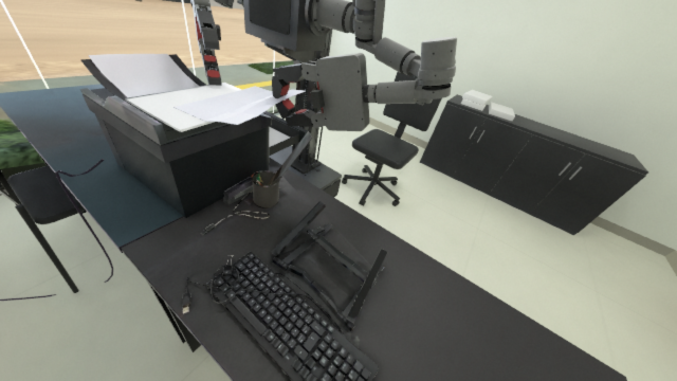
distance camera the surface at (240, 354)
approx. 19.9 inches

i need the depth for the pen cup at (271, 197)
approx. 32.1 inches

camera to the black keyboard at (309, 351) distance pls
approx. 20.2 inches

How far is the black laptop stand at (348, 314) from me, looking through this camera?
approx. 22.8 inches

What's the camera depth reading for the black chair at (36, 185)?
approx. 42.2 inches

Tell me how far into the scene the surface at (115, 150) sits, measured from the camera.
approx. 32.0 inches

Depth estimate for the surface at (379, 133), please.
approx. 83.7 inches

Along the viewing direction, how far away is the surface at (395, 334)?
approx. 23.3 inches

